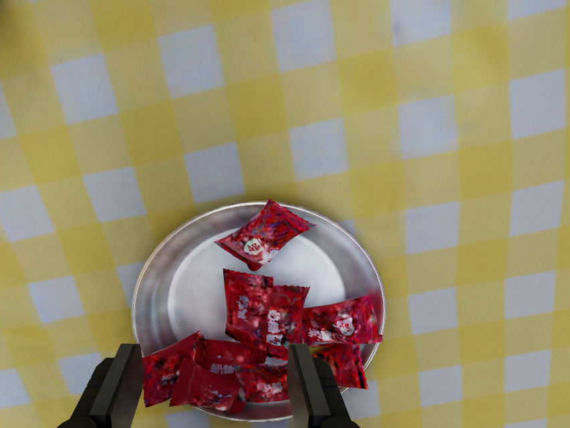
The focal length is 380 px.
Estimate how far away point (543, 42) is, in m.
0.18
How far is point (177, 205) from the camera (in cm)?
20.6
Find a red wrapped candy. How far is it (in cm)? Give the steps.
Location: (242, 307)
Edge pixels: (226, 307), (268, 311)
Span in the image = sqrt((268 - 226)**2 + (311 - 307)**2) = 42 px
Actual span ~ 2.3 cm
Depth = focal length * actual span / span in the image = 380 * 2.3 / 42 = 20.8 cm
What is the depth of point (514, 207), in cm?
20.5
